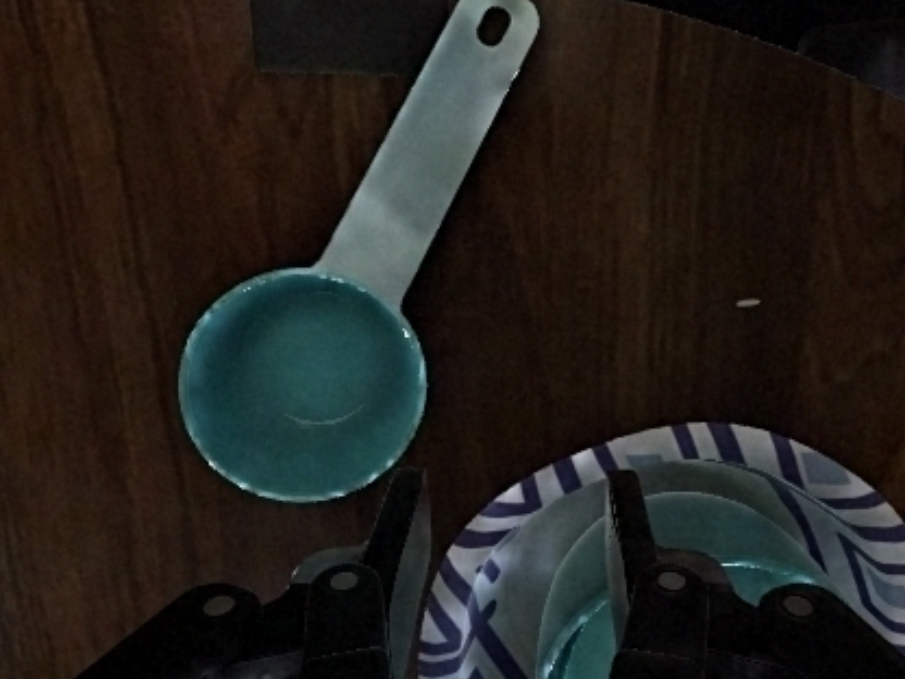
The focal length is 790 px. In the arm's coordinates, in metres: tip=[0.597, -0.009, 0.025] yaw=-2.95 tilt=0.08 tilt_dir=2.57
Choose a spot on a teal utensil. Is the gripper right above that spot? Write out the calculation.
Teal utensil: pixel (327, 329)
Where the gripper would land: (510, 381)
Offset right in the picture ≈ -0.053 m
Offset up in the picture ≈ 0.019 m
Picture right, in the arm's axes = (cos(yaw), sin(yaw)) = (cos(-2.95), sin(-2.95)) = (-0.982, -0.190)
Picture up, in the arm's axes = (-sin(yaw), cos(yaw)) = (0.190, -0.982)
Move = offset right × picture right + offset up × picture up = -0.053 × (-0.982, -0.190) + 0.019 × (0.190, -0.982) = (0.056, -0.009) m
New position = tip + move = (0.597, -0.009) + (0.056, -0.009) = (0.653, -0.018) m
Length of the move = √(0.056² + (-0.009)²) = 0.057 m
Lined up (within 0.02 m)? 0.057 ≥ 0.02, so no
